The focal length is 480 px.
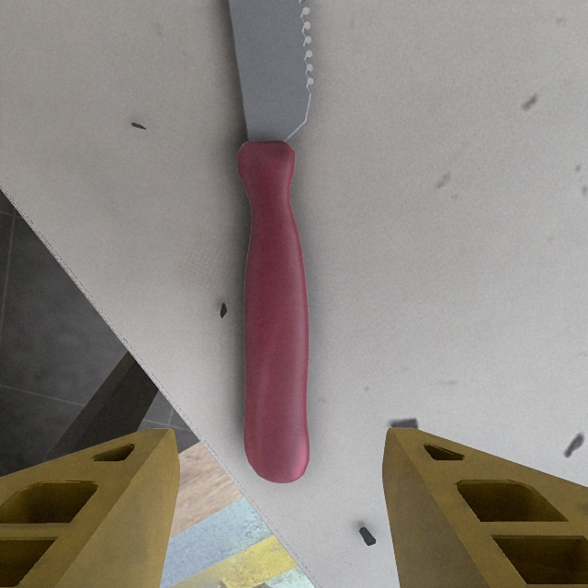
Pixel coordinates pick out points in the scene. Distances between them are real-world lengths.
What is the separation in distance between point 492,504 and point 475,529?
1.6 centimetres

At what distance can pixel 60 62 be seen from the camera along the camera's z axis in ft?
0.415

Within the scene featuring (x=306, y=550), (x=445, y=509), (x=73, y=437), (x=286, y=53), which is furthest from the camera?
(x=73, y=437)

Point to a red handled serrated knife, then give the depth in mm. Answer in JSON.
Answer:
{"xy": [281, 459], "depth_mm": 155}

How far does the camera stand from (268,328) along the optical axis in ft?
0.459

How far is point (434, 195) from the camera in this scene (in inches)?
5.38

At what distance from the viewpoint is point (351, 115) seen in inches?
5.11

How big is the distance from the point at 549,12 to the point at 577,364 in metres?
0.103

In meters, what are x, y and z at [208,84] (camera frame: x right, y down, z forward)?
(-0.023, -0.056, 0.128)

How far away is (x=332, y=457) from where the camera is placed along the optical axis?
0.550 ft

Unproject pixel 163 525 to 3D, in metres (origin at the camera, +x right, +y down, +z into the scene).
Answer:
(-0.023, 0.042, 0.085)

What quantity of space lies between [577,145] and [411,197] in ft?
0.153

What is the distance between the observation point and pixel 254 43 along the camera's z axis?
0.120 m

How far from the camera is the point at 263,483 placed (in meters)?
0.172

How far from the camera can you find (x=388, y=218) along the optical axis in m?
0.139

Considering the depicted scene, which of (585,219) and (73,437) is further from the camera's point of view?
(73,437)

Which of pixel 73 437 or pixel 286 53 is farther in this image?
pixel 73 437

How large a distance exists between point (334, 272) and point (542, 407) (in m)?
0.085
